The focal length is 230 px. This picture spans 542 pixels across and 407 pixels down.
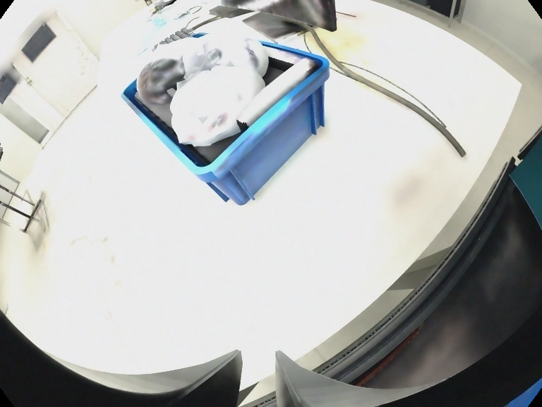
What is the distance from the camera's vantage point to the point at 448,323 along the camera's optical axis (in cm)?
13.7

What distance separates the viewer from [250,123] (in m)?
0.17

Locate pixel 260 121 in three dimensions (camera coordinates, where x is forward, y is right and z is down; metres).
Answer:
(0.169, -0.009, -0.065)

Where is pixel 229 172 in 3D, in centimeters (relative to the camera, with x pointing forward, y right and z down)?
(18.4, -3.5, -2.6)

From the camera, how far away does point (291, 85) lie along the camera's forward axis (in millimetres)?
179

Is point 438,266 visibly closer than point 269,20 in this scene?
Yes

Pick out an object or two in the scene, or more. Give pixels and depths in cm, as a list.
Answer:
- cables (450, 138): 20.7 cm

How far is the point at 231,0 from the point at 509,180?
0.58 meters

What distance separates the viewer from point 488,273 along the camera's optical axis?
0.459 ft

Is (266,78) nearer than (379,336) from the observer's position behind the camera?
No

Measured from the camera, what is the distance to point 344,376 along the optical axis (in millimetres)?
128

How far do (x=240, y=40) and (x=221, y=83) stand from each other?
60 millimetres

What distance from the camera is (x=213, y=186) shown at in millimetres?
212

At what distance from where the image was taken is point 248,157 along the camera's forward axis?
192mm

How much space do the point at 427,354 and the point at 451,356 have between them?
0.093ft

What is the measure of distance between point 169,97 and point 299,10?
0.759 ft

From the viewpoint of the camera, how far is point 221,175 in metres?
0.17

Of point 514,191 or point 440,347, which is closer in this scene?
point 440,347
